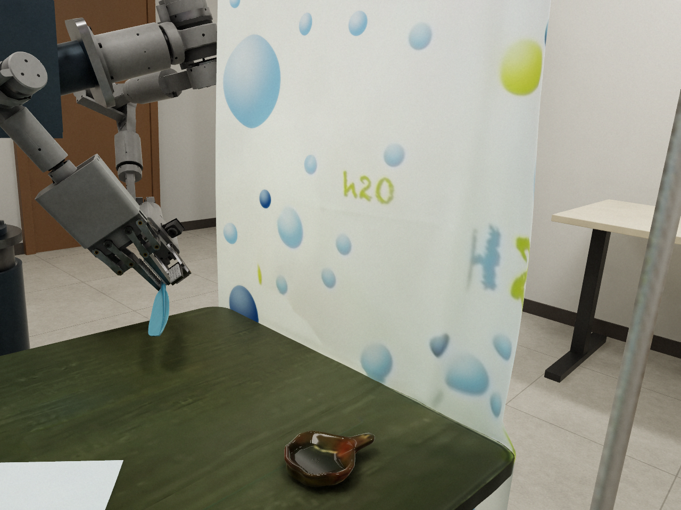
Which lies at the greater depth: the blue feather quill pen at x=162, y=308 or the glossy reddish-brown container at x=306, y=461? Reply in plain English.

Comparing how far the blue feather quill pen at x=162, y=308 and the glossy reddish-brown container at x=306, y=461 are from the camera, the farther is the blue feather quill pen.

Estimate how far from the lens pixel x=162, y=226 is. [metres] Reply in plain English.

Along the camera's viewing axis, pixel x=162, y=226 is 1.021 m out.

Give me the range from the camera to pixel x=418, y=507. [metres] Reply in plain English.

The range from the camera to pixel x=418, y=507 is 0.524 m.

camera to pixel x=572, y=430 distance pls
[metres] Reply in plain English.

Pixel x=572, y=430 has a depth from the camera of 2.025 m.

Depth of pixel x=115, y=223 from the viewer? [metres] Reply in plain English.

Pixel x=115, y=223 appears at a camera distance of 0.775 m.

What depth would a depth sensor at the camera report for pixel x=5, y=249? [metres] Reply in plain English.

Pixel x=5, y=249 lies at roughly 0.890 m from the camera.

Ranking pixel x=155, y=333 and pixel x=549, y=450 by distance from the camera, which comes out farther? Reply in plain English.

Of pixel x=155, y=333 and pixel x=549, y=450, the more distant from the viewpoint is pixel x=549, y=450.

